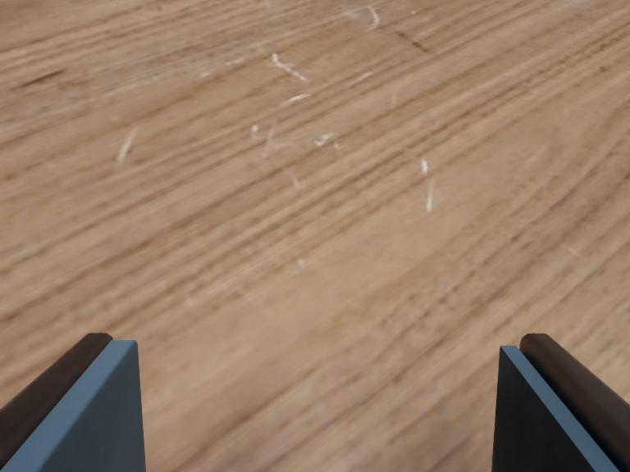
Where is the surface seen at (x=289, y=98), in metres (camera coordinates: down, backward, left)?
(-0.050, -0.221, 0.009)

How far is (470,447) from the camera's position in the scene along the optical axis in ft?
0.46

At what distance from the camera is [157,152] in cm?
19.5

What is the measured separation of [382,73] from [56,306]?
5.87 inches

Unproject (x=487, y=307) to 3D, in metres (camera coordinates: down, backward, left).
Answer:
(0.020, -0.168, -0.047)

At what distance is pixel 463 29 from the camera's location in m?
0.27

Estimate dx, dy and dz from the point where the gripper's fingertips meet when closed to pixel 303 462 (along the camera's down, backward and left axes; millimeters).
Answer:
(26, -54, 3)

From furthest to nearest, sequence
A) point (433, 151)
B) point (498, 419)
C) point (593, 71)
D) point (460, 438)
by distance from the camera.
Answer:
1. point (593, 71)
2. point (433, 151)
3. point (460, 438)
4. point (498, 419)

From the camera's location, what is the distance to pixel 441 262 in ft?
0.58

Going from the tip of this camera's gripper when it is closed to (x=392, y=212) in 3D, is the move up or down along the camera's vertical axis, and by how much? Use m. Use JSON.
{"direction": "up", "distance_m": 0.031}

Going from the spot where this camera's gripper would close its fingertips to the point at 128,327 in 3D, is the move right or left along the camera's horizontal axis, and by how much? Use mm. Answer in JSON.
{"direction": "left", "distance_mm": 46}

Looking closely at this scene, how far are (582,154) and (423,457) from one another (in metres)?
0.13

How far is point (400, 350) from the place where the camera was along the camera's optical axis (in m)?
0.16

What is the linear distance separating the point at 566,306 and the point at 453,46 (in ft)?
0.44

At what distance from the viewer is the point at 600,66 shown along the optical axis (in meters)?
0.26

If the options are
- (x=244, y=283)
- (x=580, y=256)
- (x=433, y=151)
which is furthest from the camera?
(x=433, y=151)

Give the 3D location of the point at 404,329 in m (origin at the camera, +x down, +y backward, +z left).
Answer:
(0.025, -0.160, -0.023)

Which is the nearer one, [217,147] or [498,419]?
[498,419]

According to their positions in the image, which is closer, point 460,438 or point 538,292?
point 460,438

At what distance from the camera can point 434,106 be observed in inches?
8.97

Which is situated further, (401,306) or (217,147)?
(217,147)

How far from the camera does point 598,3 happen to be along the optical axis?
0.988 ft

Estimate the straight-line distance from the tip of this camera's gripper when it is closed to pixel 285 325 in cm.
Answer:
7.7

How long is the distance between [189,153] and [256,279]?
5.4cm

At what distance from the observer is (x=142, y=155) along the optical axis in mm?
193
